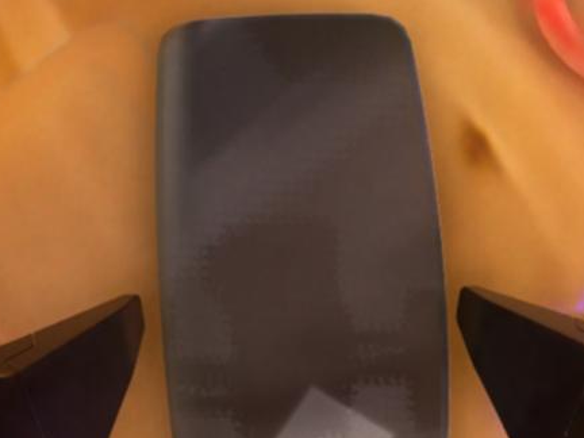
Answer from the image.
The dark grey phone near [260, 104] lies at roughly eleven centimetres from the camera.
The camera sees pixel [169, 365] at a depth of ten centimetres.
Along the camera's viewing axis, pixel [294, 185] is eleven centimetres out.
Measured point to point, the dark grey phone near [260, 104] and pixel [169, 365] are seven centimetres apart.
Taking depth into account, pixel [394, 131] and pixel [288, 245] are four centimetres apart.
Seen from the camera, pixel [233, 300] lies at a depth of eleven centimetres.
